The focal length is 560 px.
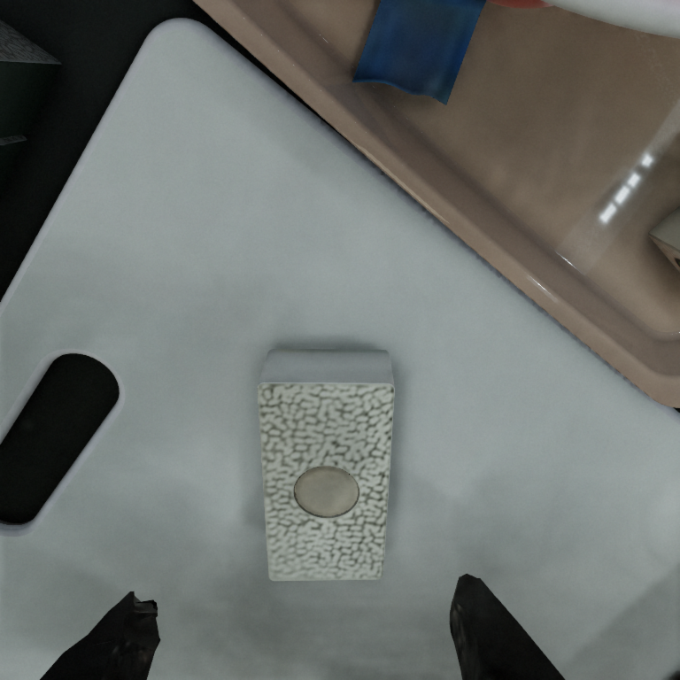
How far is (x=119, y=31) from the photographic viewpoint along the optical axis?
139 millimetres

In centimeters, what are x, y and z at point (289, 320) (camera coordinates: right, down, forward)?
(-1.5, -0.6, 16.4)

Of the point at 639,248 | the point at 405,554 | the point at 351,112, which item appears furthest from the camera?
the point at 405,554

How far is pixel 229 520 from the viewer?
0.196 metres

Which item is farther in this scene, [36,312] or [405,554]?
[405,554]

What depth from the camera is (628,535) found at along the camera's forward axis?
19.7cm

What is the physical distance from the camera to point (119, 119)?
14.2 cm

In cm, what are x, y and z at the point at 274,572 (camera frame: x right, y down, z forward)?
(-2.1, 7.3, 17.7)

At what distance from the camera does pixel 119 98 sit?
0.460ft

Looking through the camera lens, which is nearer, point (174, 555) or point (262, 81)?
point (262, 81)

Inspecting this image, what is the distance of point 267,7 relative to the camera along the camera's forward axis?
0.130 meters

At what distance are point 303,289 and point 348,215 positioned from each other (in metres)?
0.025

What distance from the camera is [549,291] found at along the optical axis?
5.97 inches

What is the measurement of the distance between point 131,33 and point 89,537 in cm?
16.3

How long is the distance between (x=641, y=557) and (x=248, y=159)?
189 mm

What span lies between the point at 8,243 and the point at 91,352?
1.52 inches

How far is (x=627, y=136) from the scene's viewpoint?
0.144 m
